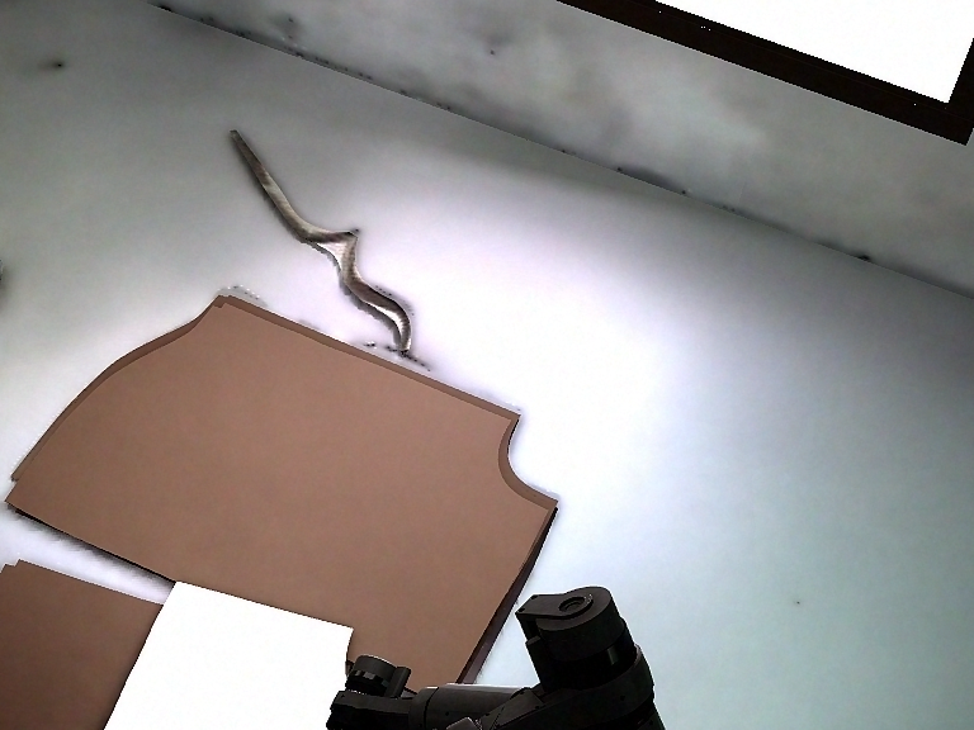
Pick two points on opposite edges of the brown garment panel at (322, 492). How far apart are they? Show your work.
Real span ≈ 54.2 cm
Opposite edges: (95, 389), (513, 579)
Apparent span = √((513 - 95)² + (579 - 389)²) = 459 px
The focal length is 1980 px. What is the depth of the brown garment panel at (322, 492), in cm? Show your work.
Depth = focal length × real span / apparent span = 1980 × 54.2 / 459 = 233.8 cm
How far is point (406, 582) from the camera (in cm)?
220.9
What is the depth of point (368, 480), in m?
2.285
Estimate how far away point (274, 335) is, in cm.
239.7
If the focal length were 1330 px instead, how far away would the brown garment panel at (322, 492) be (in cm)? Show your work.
Depth = focal length × real span / apparent span = 1330 × 54.2 / 459 = 157.1 cm
